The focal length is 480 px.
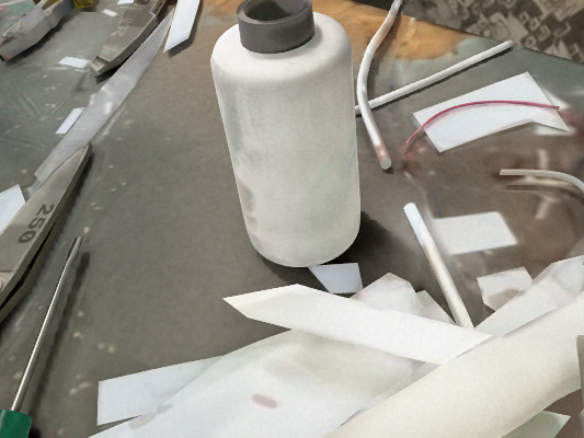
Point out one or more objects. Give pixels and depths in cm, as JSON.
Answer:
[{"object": "white cylinder", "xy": [294, 150], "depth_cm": 19.0}, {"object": "thin white sleeve", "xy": [457, 68], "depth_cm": 34.4}, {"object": "green screwdriver", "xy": [9, 423], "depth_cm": 19.4}, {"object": "white insulation offcut", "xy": [485, 115], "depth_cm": 31.1}]

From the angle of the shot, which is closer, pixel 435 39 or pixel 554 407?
pixel 554 407

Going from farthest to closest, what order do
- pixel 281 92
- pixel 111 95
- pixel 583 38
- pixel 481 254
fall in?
pixel 583 38, pixel 111 95, pixel 481 254, pixel 281 92

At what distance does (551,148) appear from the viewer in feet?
0.953

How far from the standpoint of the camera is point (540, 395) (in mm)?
166

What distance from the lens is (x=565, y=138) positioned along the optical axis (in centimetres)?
29.4

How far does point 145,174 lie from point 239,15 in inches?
6.47

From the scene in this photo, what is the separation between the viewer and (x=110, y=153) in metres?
0.329

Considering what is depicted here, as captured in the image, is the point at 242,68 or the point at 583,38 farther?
the point at 583,38

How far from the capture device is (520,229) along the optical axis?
0.255m

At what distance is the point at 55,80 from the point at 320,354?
336 mm

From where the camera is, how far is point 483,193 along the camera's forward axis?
0.273 meters

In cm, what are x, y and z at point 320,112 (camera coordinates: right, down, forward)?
(1.1, -4.0, 18.1)

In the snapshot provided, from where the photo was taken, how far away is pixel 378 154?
29.1 centimetres

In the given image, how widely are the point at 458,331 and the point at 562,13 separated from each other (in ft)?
2.604

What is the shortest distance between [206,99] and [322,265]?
0.586 feet

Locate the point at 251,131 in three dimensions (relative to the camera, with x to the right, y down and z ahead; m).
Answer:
(-0.016, -0.034, 0.187)

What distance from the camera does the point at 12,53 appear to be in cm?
42.3
